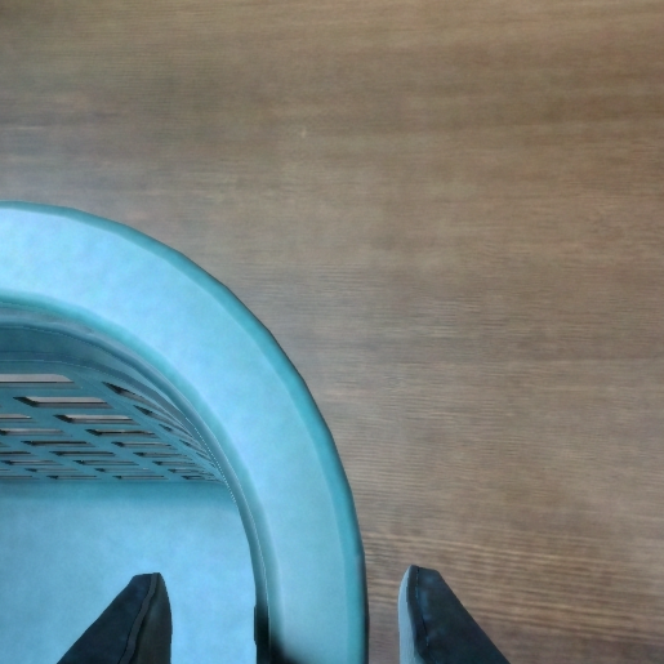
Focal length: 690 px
Operator: Does aligning the hand with the point at 183,656 involve moving right? (Y/N)
Robot: N
Operator: what's the forward distance to the point at 503,74 from the fingertips along the tool axis
No need to be exact.
Robot: 0.38 m
Operator: To center the point at 503,74 on the gripper's axis, what sideways and vertical motion is required? No need to be exact.
Robot: 0.13 m right, 0.05 m up
Operator: On the wrist camera, does the arm need to shift up or down to be pointed dead at the point at 183,656?
Robot: Down
Operator: how far sideways is the point at 107,420 from the tool tip
No need to be exact.
Robot: 0.05 m left
Operator: What's the camera's distance to the point at 107,420? No need to be exact.
Robot: 0.21 m
Operator: How far does the hand have to reach forward to get level with the point at 183,656? No need to be exact.
Robot: 0.18 m
